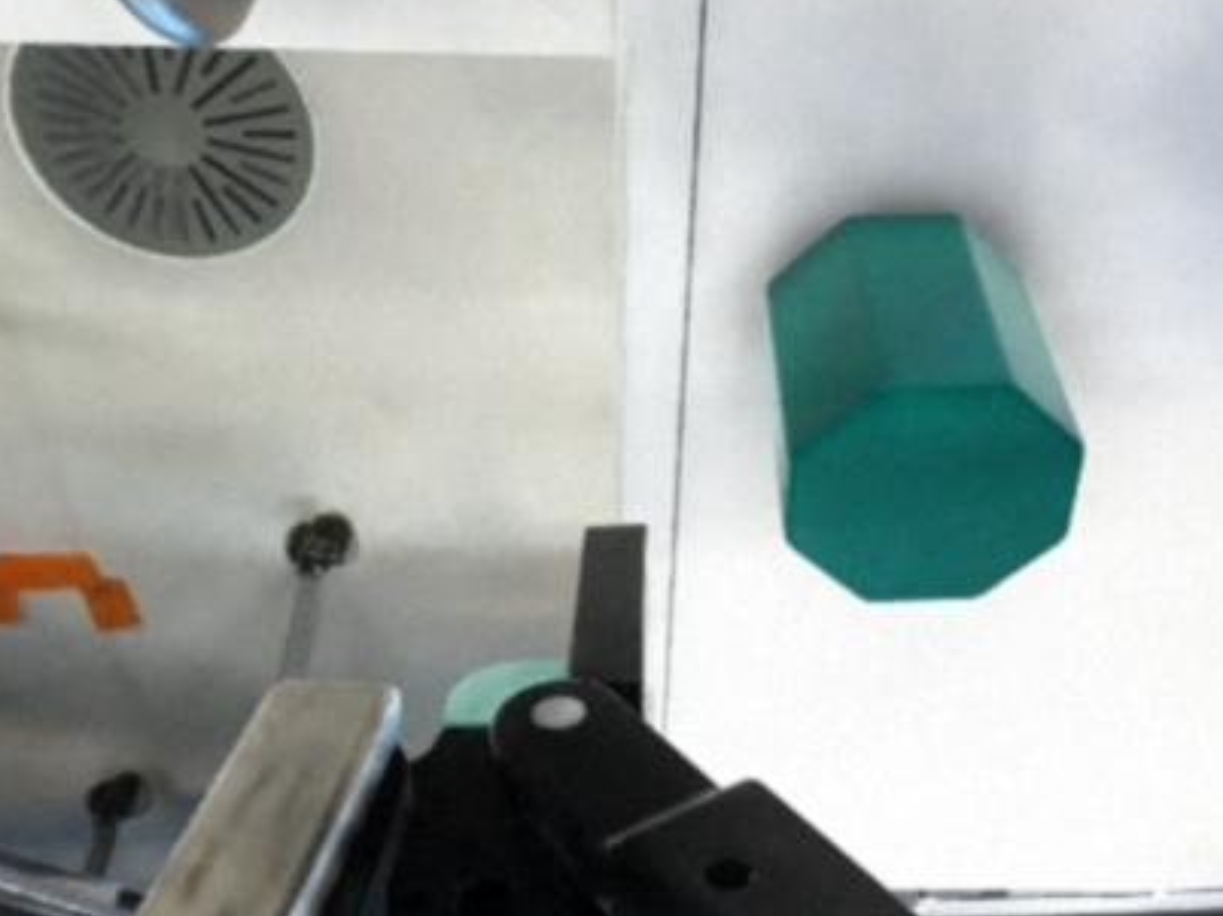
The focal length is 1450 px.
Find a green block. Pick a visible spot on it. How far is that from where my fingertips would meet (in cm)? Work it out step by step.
Where the fingertips would meet: pixel (939, 544), depth ≈ 17.2 cm
Green block: pixel (911, 339), depth ≈ 17.8 cm
Ahead = object depth − fingertip depth = 17.8 − 17.2 = 0.6 cm
Right of the fingertips ≈ -0.2 cm
Down from the fingertips ≈ -2.5 cm
Straight-line distance = √(ahead² + right² + down²) = √(0.6² + (-0.2)² + (-2.5)²) = 2.6 cm
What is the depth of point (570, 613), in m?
1.453
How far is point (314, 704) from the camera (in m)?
0.116
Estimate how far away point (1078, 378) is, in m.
0.222
